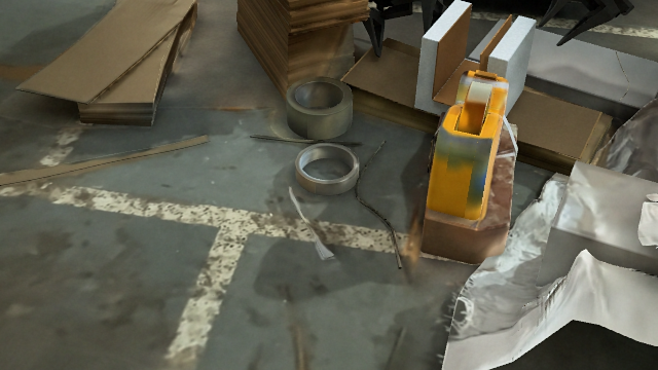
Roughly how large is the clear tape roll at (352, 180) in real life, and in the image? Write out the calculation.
True span ≈ 8.9 cm
Edge pixels: (295, 169), (358, 169)
Span in the image = 358 - 295 = 63 px
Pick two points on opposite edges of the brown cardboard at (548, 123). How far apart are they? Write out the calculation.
True span ≈ 12.3 cm
Edge pixels: (509, 112), (590, 135)
Span in the image = √((590 - 509)² + (135 - 112)²) = 84 px
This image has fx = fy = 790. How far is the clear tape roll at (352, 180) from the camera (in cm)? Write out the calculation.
Depth = focal length × true span / span in the image = 790 × 8.9 / 63 = 111.6 cm
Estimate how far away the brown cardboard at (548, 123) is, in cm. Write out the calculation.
Depth = focal length × true span / span in the image = 790 × 12.3 / 84 = 115.7 cm
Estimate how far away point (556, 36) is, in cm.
138.5
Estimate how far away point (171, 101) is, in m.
1.28
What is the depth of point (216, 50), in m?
1.39
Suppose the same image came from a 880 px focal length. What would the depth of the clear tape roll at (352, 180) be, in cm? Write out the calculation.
Depth = focal length × true span / span in the image = 880 × 8.9 / 63 = 124.3 cm
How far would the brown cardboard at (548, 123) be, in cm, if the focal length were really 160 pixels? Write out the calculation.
Depth = focal length × true span / span in the image = 160 × 12.3 / 84 = 23.4 cm
